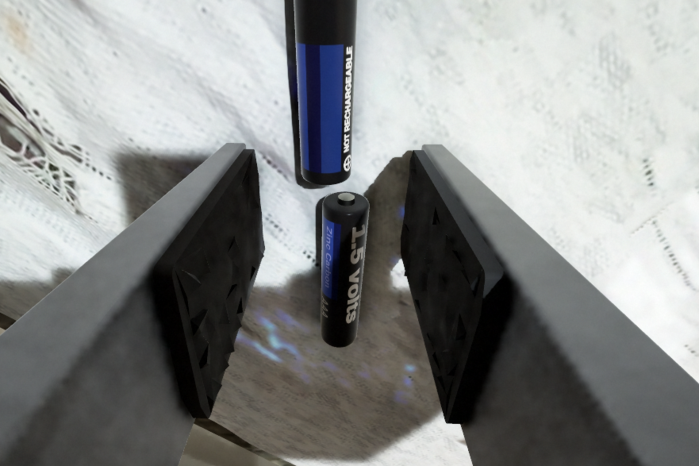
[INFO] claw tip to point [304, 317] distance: 42 mm
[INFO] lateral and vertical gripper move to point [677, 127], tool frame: right 69 mm; up 15 mm
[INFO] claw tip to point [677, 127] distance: 71 mm
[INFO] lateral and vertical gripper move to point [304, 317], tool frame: left 8 mm; down 40 mm
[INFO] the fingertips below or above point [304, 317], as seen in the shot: above
